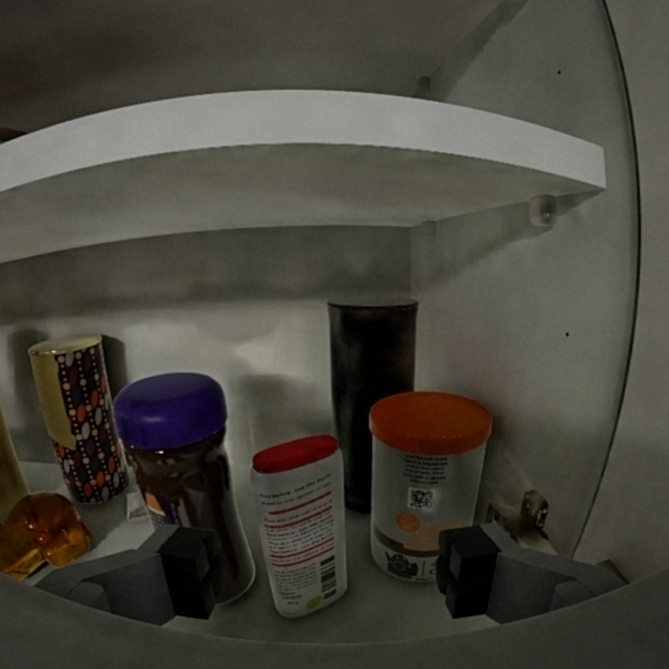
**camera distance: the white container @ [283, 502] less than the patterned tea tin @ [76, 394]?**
yes

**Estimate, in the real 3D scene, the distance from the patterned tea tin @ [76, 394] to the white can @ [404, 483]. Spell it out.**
two hundred seventy-six millimetres

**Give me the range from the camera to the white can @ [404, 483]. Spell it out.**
one hundred ninety-five millimetres

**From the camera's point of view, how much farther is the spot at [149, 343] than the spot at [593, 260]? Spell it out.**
two hundred nine millimetres

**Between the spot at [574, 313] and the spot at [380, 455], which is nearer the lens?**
the spot at [574, 313]

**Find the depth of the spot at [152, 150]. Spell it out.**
ninety millimetres

